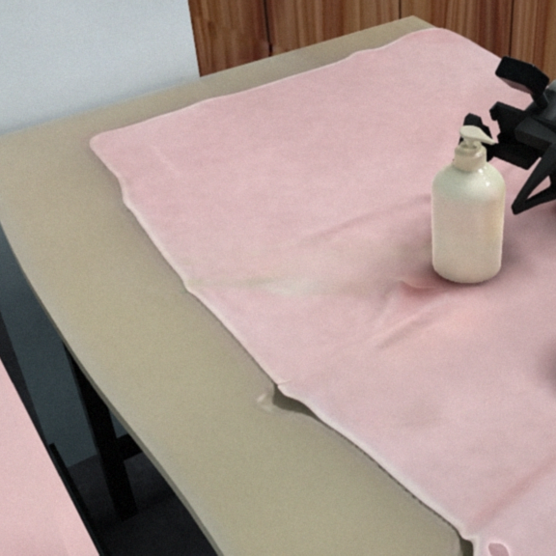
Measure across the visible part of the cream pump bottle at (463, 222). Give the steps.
Physical size ≈ 7.6 cm
Edges: (431, 222), (503, 222)
Apparent size = 503 − 431 = 72 px
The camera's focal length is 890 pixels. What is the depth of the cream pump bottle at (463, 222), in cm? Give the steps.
Depth = focal length × physical size / apparent size = 890 × 7.6 / 72 = 93.9 cm
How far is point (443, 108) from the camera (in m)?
1.32
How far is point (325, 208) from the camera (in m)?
1.13
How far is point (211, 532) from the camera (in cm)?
73.0
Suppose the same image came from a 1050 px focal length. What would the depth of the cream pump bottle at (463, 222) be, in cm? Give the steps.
Depth = focal length × physical size / apparent size = 1050 × 7.6 / 72 = 110.8 cm
